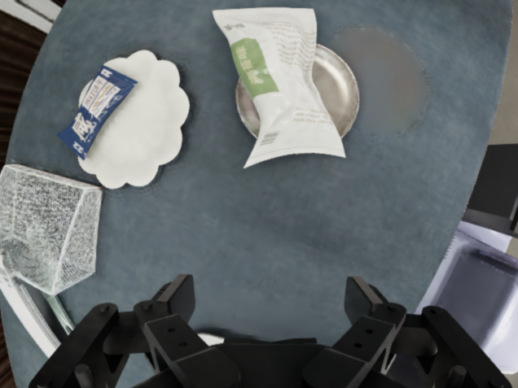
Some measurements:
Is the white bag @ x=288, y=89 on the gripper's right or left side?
right
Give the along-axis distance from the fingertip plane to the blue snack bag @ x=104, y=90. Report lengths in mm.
128 millimetres
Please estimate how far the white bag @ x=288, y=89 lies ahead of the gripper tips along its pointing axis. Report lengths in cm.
9.8 centimetres
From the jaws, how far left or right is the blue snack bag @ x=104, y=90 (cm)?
left: 19.0 centimetres
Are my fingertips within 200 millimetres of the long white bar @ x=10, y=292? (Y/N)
N
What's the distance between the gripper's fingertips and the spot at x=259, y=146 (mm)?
144 millimetres
